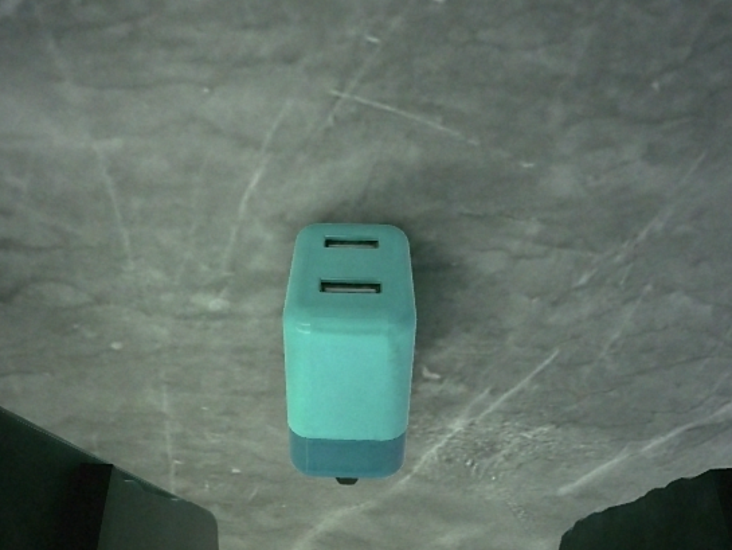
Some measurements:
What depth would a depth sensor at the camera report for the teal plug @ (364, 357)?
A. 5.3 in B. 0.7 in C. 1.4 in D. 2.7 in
A. 5.3 in
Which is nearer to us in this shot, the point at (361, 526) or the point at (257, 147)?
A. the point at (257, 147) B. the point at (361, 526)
A. the point at (257, 147)
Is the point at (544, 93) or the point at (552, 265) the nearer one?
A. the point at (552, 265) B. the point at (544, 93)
B. the point at (544, 93)
